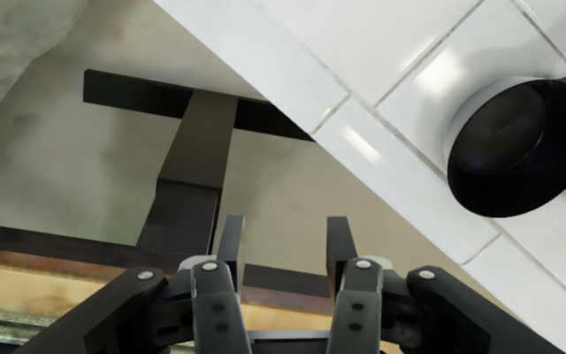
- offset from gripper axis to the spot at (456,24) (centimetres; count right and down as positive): +10.5, -7.3
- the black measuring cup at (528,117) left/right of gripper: right
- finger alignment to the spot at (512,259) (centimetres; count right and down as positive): +17.0, +9.8
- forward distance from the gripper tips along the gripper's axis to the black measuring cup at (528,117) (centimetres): 15.9
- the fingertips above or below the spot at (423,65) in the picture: below
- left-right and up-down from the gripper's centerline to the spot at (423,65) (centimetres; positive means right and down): +8.7, -4.7
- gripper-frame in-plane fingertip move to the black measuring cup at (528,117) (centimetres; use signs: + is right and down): +15.9, -1.4
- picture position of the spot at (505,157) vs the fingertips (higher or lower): higher
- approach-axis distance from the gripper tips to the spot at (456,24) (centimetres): 15.5
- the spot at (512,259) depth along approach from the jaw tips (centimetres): 17.4
